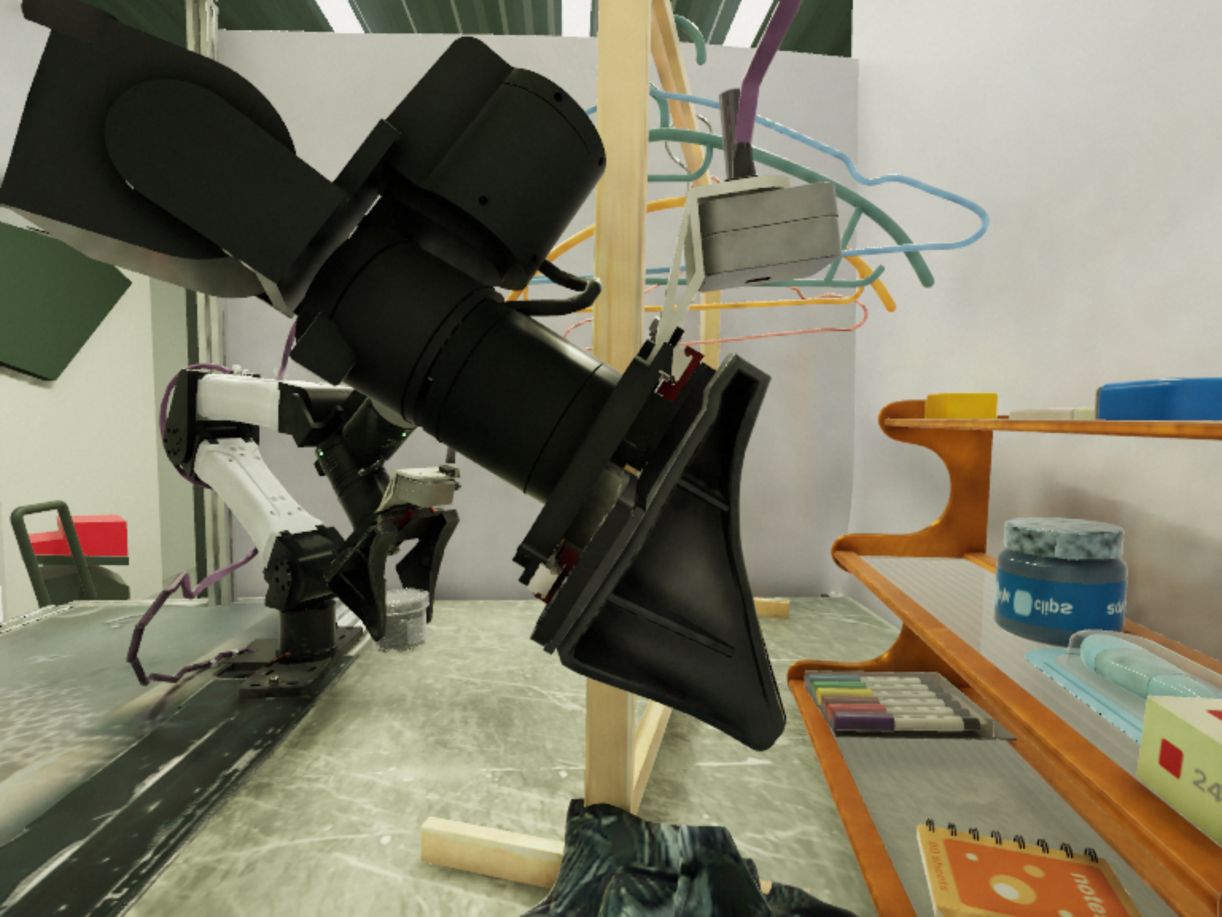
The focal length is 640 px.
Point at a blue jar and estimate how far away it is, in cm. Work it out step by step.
Location: (1047, 605)
Edges: (1055, 645), (1063, 559)
Size in the image = √((1063 - 1055)² + (645 - 559)²) = 86 px
Real size ≈ 5.2 cm
Distance = focal length · real size / size in the image = 640 · 5.2 / 86 = 38.7 cm
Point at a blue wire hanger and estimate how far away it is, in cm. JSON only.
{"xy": [982, 228], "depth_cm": 33.2}
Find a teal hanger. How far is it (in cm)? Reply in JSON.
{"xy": [861, 204], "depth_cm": 48.3}
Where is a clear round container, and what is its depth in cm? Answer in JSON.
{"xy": [412, 639], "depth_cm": 63.9}
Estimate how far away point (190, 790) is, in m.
0.494
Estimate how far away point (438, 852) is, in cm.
41.5
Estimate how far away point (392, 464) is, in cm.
103.1
